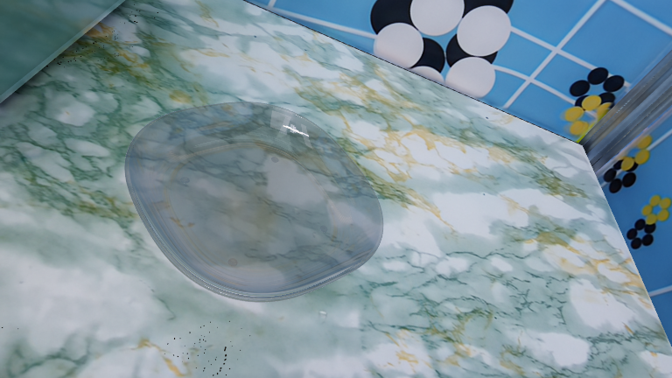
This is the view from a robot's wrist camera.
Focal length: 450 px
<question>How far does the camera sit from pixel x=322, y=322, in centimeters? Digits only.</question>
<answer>24.8</answer>
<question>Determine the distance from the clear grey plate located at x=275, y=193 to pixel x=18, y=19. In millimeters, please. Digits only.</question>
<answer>168</answer>
